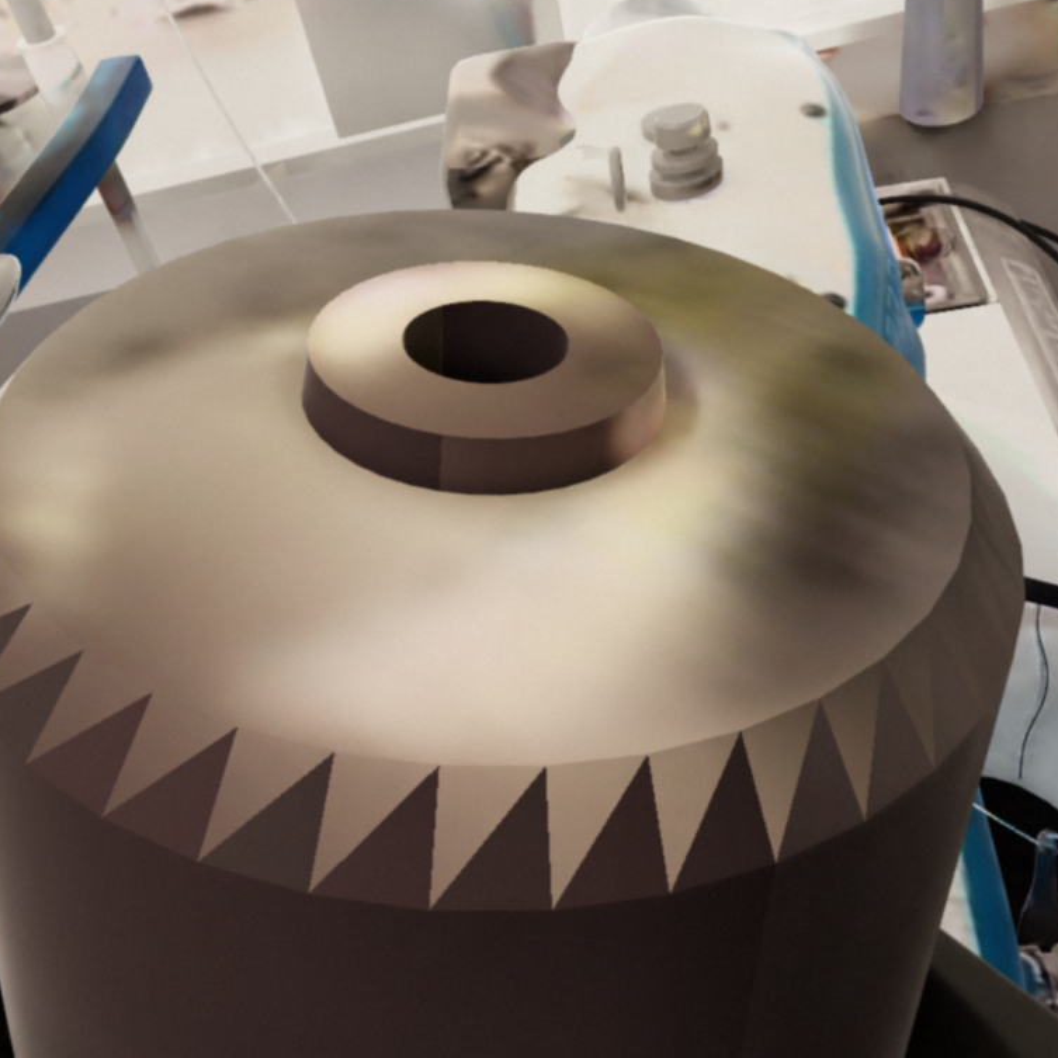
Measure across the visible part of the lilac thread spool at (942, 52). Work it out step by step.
True size ≈ 4.8 cm
Opposite edges: (902, 52), (983, 52)
Apparent size = 983 − 902 = 81 px
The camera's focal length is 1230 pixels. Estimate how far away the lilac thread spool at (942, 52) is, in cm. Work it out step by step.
Depth = focal length × true size ÷ apparent size = 1230 × 4.8 ÷ 81 = 72.9 cm
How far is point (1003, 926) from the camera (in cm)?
22.3
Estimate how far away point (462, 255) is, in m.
0.08
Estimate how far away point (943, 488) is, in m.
0.06
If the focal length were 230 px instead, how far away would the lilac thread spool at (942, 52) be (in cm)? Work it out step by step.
Depth = focal length × true size ÷ apparent size = 230 × 4.8 ÷ 81 = 13.6 cm
